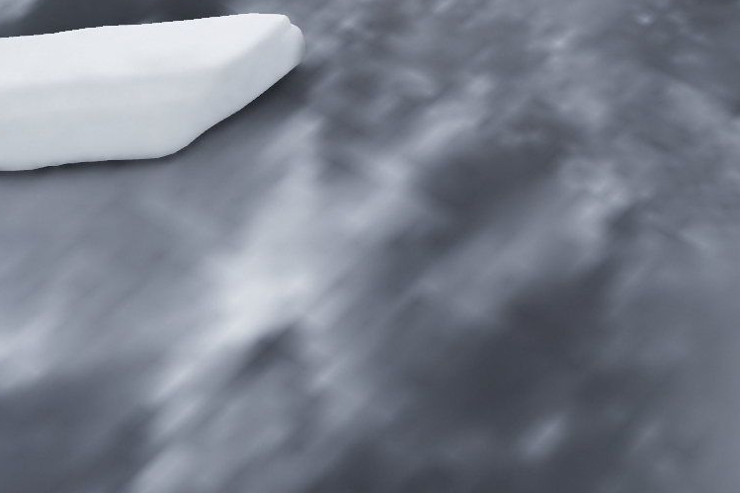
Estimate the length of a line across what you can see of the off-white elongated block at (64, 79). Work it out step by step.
True span ≈ 4.5 cm
Edges: (60, 31), (73, 162)
Apparent span = √((73 - 60)² + (162 - 31)²) = 132 px
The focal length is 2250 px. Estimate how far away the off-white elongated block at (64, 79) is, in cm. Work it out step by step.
Depth = focal length · true span / apparent span = 2250 · 4.5 / 132 = 76.7 cm
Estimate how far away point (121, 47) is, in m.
0.756
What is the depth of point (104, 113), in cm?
74.9
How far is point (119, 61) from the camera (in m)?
0.751
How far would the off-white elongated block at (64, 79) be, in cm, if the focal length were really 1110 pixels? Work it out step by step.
Depth = focal length · true span / apparent span = 1110 · 4.5 / 132 = 37.8 cm
